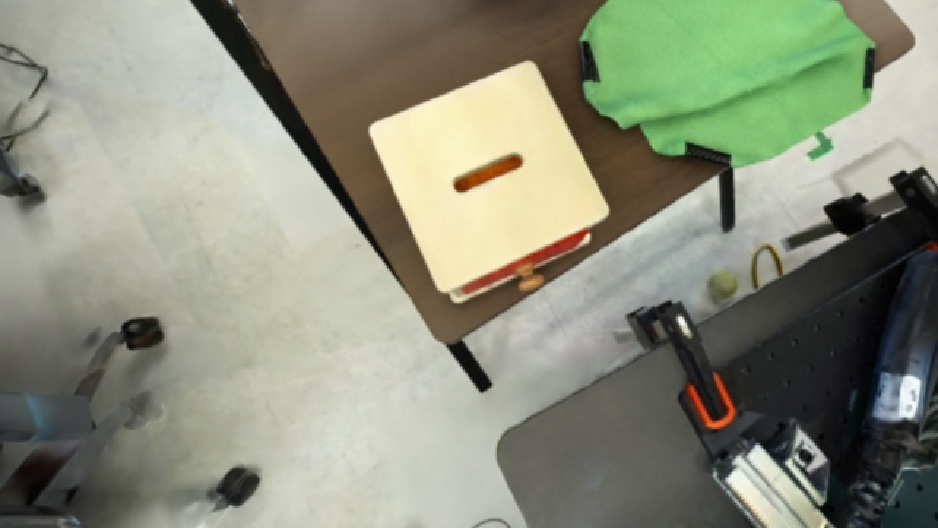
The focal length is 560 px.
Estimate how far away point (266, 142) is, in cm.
127.6
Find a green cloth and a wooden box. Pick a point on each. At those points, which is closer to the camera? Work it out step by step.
Green cloth: pixel (766, 75), depth ≈ 59.6 cm
Wooden box: pixel (525, 117), depth ≈ 45.7 cm
Depths: 45.7 < 59.6
Closer to the camera: wooden box
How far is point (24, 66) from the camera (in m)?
1.28
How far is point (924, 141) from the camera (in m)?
1.41
